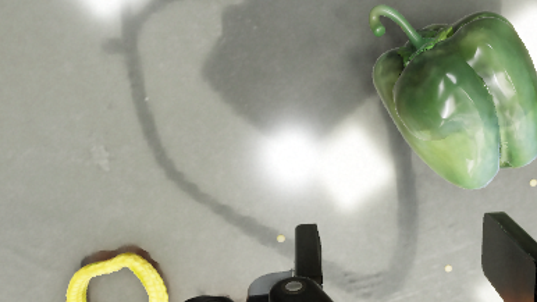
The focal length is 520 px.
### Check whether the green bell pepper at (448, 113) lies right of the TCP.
yep

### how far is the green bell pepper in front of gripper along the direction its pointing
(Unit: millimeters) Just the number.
78

